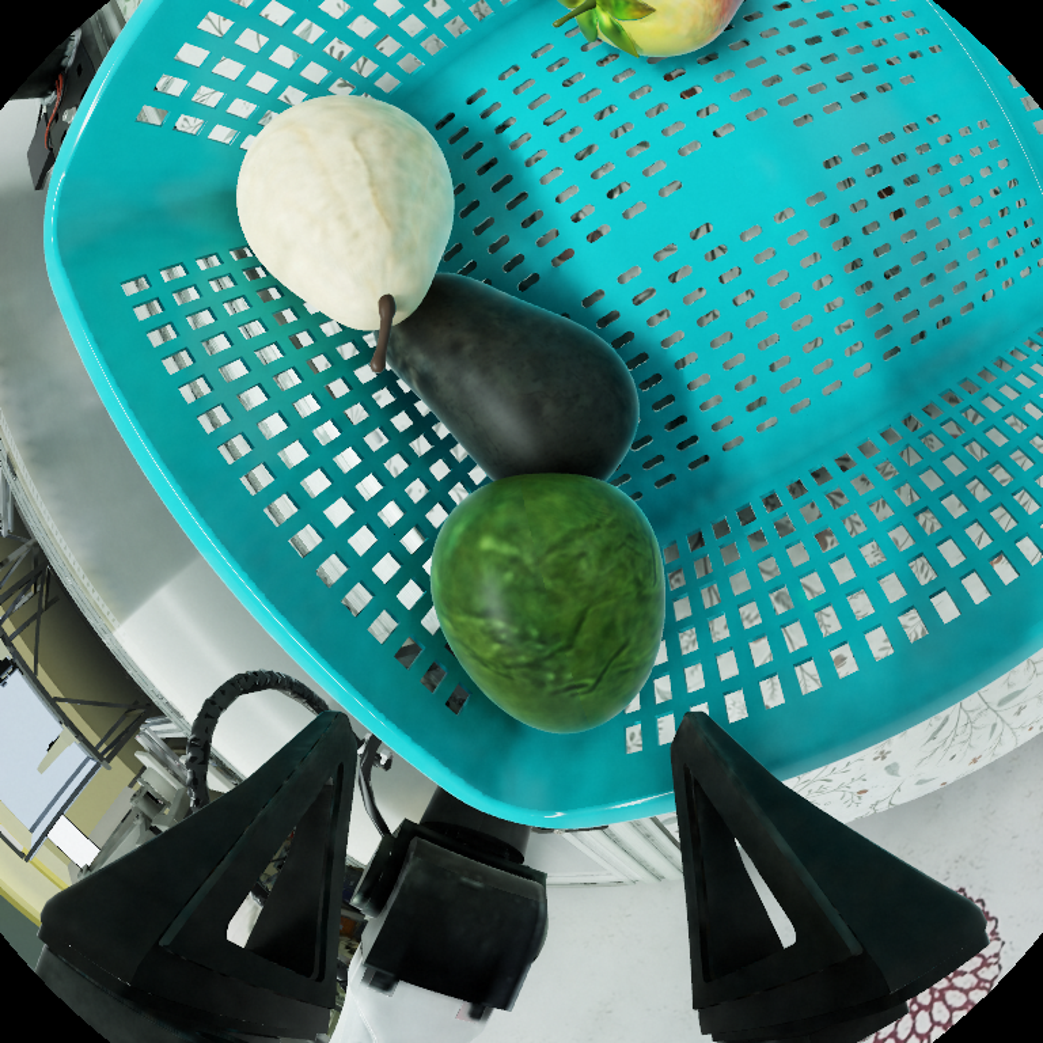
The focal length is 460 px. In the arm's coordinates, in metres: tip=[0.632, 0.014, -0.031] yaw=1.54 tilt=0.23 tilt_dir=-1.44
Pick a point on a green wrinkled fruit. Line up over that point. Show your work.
Green wrinkled fruit: pixel (523, 594)
Where the gripper would land: (525, 704)
Gap right in the image ≈ -0.002 m
Gap up in the image ≈ 0.031 m
Image right, in the arm's axes = (cos(yaw), sin(yaw)) = (cos(1.54), sin(1.54)) = (0.031, 1.000)
Image up, in the arm's axes = (-sin(yaw), cos(yaw)) = (-1.000, 0.031)
Move = gap right × image right + gap up × image up = -0.002 × (0.031, 1.000) + 0.031 × (-1.000, 0.031) = (-0.031, -0.001) m
New position = tip + move = (0.632, 0.014) + (-0.031, -0.001) = (0.601, 0.013) m
Length of the move = √((-0.031)² + (-0.001)²) = 0.031 m
Lined up before moving (within 0.02 m)? 0.031 ≥ 0.02, so no
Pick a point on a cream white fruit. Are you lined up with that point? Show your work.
Cream white fruit: pixel (345, 173)
Where the gripper would land: (525, 704)
Gap right in the image ≈ -0.051 m
Gap up in the image ≈ 0.122 m
Image right, in the arm's axes = (cos(yaw), sin(yaw)) = (cos(1.54), sin(1.54)) = (0.031, 1.000)
Image up, in the arm's axes = (-sin(yaw), cos(yaw)) = (-1.000, 0.031)
Move = gap right × image right + gap up × image up = -0.051 × (0.031, 1.000) + 0.122 × (-1.000, 0.031) = (-0.124, -0.047) m
New position = tip + move = (0.632, 0.014) + (-0.124, -0.047) = (0.508, -0.033) m
Length of the move = √((-0.124)² + (-0.047)²) = 0.133 m
Lined up (within 0.02 m)? 0.133 ≥ 0.02, so no
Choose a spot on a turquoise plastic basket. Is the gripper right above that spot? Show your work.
Turquoise plastic basket: pixel (141, 205)
Where the gripper would land: (525, 704)
Gap right in the image ≈ -0.128 m
Gap up in the image ≈ 0.135 m
Image right, in the arm's axes = (cos(yaw), sin(yaw)) = (cos(1.54), sin(1.54)) = (0.031, 1.000)
Image up, in the arm's axes = (-sin(yaw), cos(yaw)) = (-1.000, 0.031)
Move = gap right × image right + gap up × image up = -0.128 × (0.031, 1.000) + 0.135 × (-1.000, 0.031) = (-0.139, -0.124) m
New position = tip + move = (0.632, 0.014) + (-0.139, -0.124) = (0.493, -0.110) m
Length of the move = √((-0.139)² + (-0.124)²) = 0.186 m
Lined up (within 0.02 m)? 0.186 ≥ 0.02, so no
